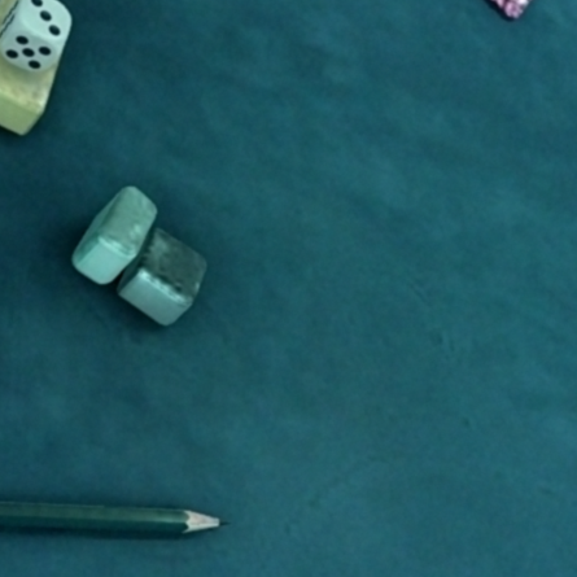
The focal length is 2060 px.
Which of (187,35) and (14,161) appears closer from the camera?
(14,161)

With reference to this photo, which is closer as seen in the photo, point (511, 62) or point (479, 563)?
point (479, 563)

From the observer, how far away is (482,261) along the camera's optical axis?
0.730 meters

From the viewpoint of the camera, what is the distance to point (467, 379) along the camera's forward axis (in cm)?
69.8

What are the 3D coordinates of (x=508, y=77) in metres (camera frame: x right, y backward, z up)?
(0.084, -0.786, 0.081)

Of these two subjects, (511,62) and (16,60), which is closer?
(16,60)

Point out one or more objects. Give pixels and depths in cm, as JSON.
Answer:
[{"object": "white die", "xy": [39, 47], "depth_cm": 63.1}]

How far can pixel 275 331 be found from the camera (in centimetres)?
66.5

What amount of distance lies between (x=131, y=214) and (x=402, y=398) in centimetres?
11.6

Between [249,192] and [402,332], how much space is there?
0.070m

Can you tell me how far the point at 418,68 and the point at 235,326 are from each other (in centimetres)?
15.5

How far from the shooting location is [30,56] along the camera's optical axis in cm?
63.4

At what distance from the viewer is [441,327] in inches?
27.71

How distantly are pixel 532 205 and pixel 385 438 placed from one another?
13.4cm

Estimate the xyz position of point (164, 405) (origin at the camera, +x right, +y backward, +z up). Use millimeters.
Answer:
(-38, -628, -36)

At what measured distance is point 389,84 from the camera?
0.749 meters

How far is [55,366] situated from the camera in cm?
61.4

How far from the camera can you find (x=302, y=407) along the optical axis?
0.655 m
